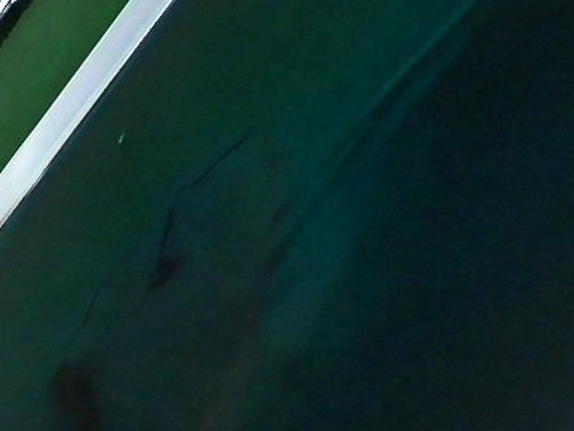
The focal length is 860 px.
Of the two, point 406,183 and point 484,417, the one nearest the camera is point 484,417.
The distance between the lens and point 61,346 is 40.3 cm.
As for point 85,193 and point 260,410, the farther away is point 85,193.
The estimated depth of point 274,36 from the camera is 38.7 cm.
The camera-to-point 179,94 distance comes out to 41.8 cm.
